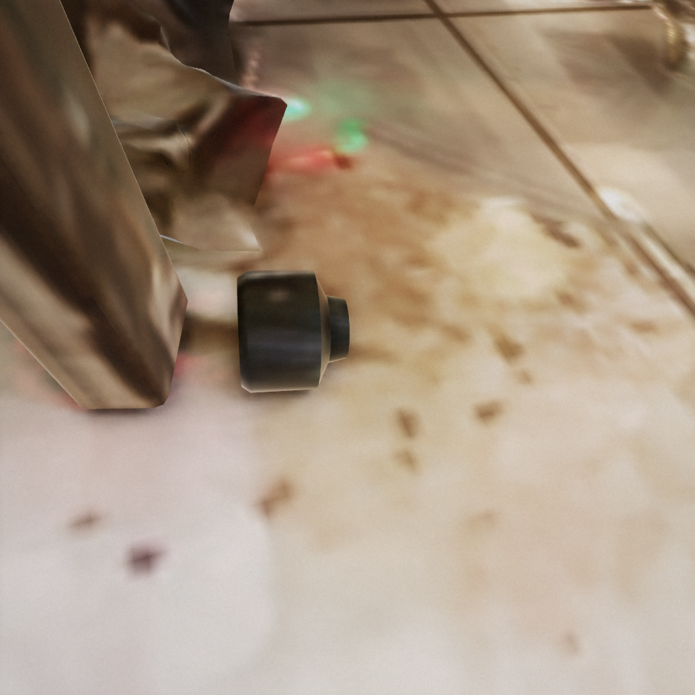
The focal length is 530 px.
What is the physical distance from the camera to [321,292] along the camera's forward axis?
0.13 metres

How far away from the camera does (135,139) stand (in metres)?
0.16

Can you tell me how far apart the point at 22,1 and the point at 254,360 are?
2.96 inches

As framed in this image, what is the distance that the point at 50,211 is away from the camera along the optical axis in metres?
0.08

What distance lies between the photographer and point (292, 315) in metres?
0.12

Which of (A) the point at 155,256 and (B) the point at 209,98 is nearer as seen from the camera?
(A) the point at 155,256

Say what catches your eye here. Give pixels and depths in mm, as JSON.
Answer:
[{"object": "black cap", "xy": [277, 311], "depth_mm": 124}]

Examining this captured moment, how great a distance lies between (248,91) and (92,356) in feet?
0.41

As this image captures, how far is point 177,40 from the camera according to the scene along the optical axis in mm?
214

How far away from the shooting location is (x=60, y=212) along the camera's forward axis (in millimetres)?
84

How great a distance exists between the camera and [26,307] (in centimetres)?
9.6

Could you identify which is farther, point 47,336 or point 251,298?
point 251,298

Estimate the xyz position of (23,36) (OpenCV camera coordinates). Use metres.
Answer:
(-0.046, -0.044, 0.075)

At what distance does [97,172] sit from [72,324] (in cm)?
2.8

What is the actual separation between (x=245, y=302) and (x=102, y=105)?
0.156 ft

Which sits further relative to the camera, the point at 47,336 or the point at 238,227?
the point at 238,227

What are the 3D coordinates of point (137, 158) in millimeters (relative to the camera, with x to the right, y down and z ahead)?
(-62, -56, 158)

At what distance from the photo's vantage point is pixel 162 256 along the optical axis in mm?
128
